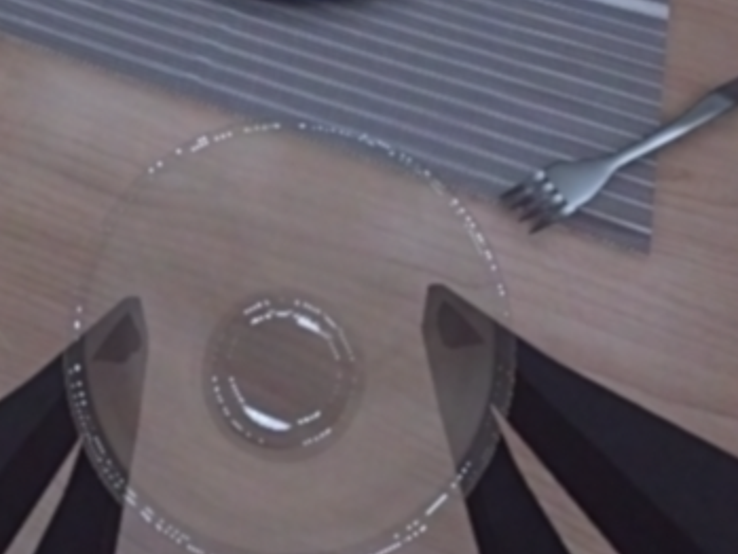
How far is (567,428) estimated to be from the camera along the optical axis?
0.227 ft

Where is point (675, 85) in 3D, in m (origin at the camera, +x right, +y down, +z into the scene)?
(0.161, -0.112, 0.292)

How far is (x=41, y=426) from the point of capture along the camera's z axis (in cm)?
6.1

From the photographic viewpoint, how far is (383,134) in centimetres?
25.1

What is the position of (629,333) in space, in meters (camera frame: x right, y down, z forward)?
(0.106, 0.016, 0.251)

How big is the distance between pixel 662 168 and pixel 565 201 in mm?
60

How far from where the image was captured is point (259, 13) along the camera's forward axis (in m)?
0.26

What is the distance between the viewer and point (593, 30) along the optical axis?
0.954ft

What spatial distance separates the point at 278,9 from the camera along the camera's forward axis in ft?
0.85

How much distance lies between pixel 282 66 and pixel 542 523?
23.1 centimetres

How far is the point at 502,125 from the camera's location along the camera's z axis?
0.26 metres

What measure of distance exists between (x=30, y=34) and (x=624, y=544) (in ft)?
1.04

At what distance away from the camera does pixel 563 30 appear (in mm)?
288
